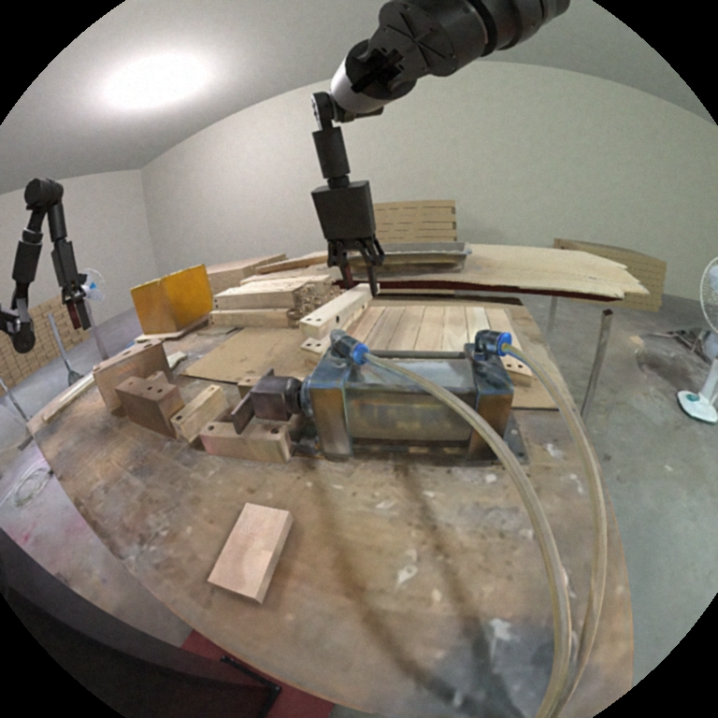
Estimate the distance from the camera to the pale wooden slat at (x=322, y=319). (in m) Digits only. 0.413
Report the point-to-point distance between the yellow wooden box at (x=176, y=292) and the pale wooden slat at (x=322, y=319). (in m) Digits only. 0.605
Are the camera and the spot at (x=235, y=307) less than 0.52 metres apart? Reply YES or NO. NO
Is the spot at (x=367, y=258) at less than 1 metre from the camera? Reply YES or NO. YES
how much farther is the yellow wooden box at (x=176, y=292) compared to the spot at (x=253, y=348)
(in m) Digits only. 0.152
